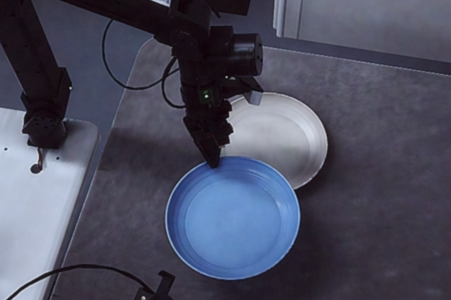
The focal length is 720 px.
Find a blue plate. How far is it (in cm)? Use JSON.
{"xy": [232, 229], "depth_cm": 107.0}
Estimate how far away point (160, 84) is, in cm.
129.7
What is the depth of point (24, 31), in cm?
97.0
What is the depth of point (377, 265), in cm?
111.7
